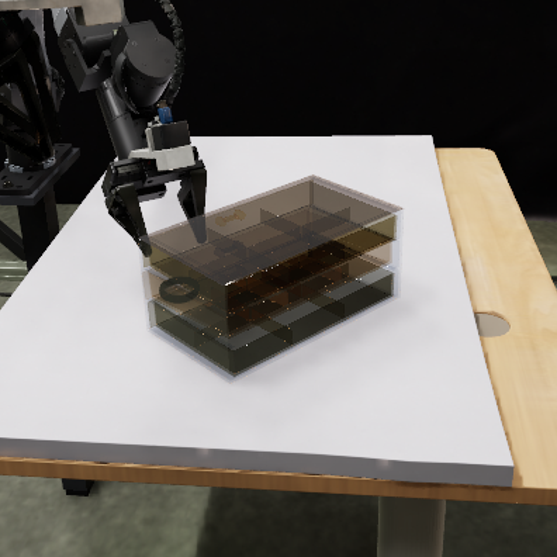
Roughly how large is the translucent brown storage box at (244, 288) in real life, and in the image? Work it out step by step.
Actual size ≈ 27.5 cm
Edge pixels: (146, 324), (403, 231)
Size in the image = √((403 - 146)² + (324 - 231)²) = 273 px
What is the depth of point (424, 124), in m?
2.115
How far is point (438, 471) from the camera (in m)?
0.665
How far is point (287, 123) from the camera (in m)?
2.193
